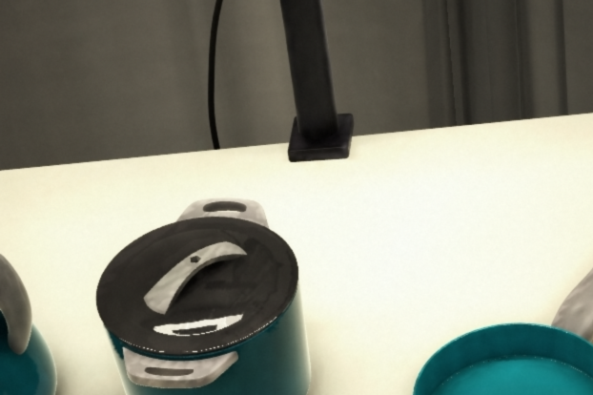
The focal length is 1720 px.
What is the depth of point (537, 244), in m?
1.072
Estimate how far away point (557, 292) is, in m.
1.037
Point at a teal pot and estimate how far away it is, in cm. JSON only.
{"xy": [244, 373], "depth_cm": 92.6}
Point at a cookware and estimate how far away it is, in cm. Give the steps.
Location: (247, 287)
Endpoints: (98, 311), (296, 261)
Size in pixels = √((296 − 98)² + (311 − 261)²) = 204 px
Physical size ≈ 11.2 cm
Depth = focal length × physical size ÷ size in pixels = 1720 × 11.2 ÷ 204 = 94.4 cm
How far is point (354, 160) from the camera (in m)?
1.155
